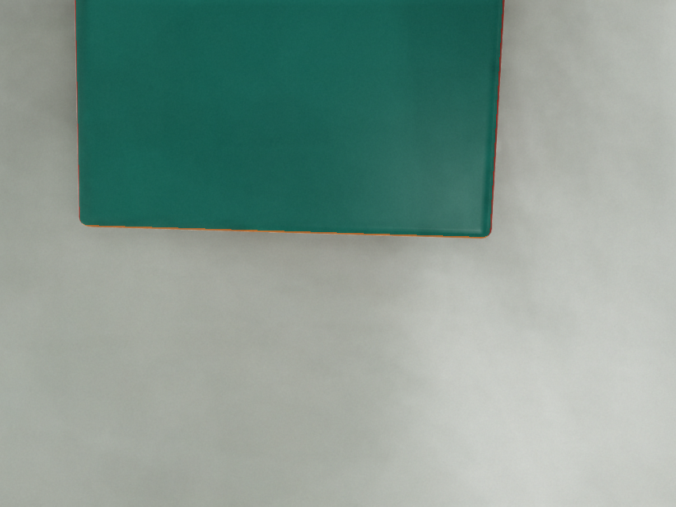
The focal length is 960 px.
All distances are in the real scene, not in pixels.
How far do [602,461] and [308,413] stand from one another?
2.40 inches

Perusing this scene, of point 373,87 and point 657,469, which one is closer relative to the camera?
point 373,87

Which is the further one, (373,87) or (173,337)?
(173,337)

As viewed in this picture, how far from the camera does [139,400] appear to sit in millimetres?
195

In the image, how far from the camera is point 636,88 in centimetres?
18.2

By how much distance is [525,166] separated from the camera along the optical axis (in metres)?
0.18

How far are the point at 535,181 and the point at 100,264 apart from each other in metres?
0.09

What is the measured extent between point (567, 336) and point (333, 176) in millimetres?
82

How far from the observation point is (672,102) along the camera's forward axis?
0.18m

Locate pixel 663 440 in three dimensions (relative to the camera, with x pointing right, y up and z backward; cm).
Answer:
(6.6, -3.8, -19.4)

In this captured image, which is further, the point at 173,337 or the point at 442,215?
the point at 173,337

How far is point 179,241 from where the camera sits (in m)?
0.19

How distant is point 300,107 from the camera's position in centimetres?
12.7

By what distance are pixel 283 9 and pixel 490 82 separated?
1.13 inches

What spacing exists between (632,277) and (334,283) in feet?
0.19

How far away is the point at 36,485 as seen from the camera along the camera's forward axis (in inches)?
7.80

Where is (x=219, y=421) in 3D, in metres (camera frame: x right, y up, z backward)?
(-0.024, -0.034, -0.195)

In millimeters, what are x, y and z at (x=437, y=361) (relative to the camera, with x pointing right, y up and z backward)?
(20, -22, -192)

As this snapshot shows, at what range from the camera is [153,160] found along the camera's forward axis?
0.422ft

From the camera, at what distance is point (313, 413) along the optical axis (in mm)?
194

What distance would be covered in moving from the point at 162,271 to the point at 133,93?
0.222ft
